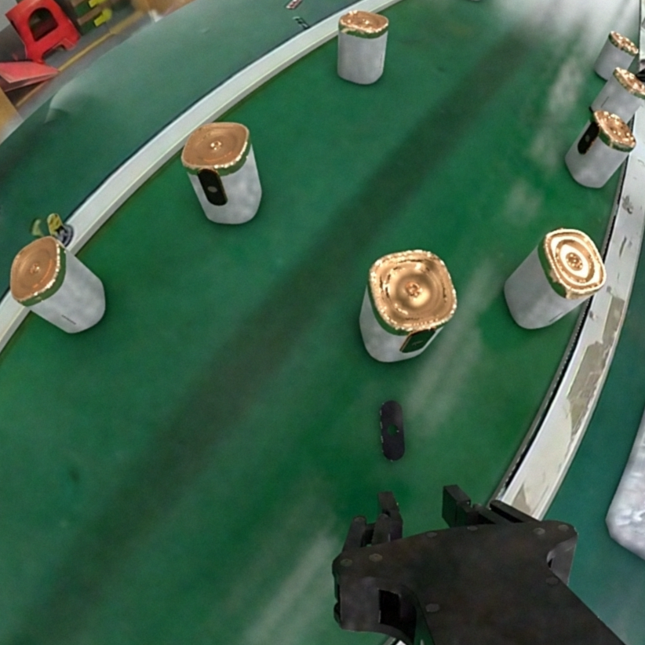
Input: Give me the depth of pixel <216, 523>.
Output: approx. 24.2 centimetres
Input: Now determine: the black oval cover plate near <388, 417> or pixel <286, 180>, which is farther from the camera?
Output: pixel <286, 180>
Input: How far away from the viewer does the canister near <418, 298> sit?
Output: approx. 22.0 centimetres
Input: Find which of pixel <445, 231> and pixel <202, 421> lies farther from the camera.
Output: pixel <445, 231>
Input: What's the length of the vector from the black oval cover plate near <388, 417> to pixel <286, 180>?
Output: approx. 22.4 centimetres
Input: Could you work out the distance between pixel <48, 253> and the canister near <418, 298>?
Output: approx. 25.9 centimetres
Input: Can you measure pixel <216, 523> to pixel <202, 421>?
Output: approx. 7.4 centimetres
